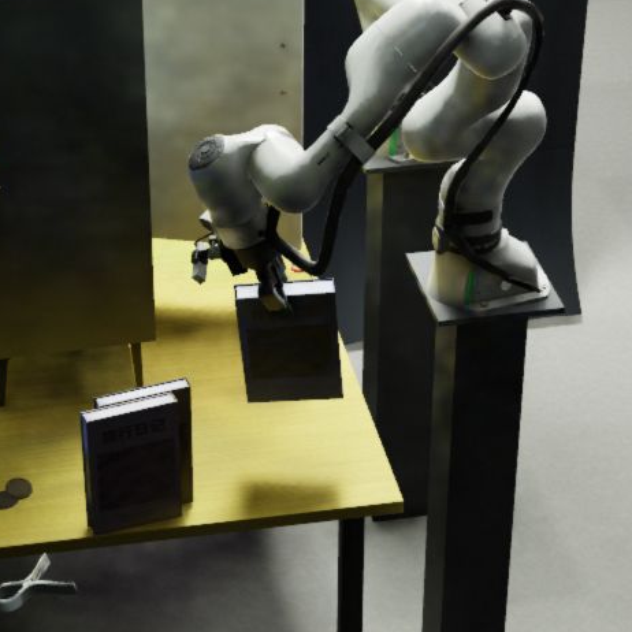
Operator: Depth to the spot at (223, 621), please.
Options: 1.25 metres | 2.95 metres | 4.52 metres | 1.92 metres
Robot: 4.52 metres
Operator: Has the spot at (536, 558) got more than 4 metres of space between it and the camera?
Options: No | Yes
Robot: Yes
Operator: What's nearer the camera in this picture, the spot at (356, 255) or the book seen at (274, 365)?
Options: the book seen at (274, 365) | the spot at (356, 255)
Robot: the book seen at (274, 365)
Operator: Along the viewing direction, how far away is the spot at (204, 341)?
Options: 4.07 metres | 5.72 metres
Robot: 4.07 metres
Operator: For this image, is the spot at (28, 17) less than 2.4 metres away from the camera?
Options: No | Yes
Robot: No
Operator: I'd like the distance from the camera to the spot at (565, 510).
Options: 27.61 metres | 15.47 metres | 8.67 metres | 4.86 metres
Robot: 4.86 metres
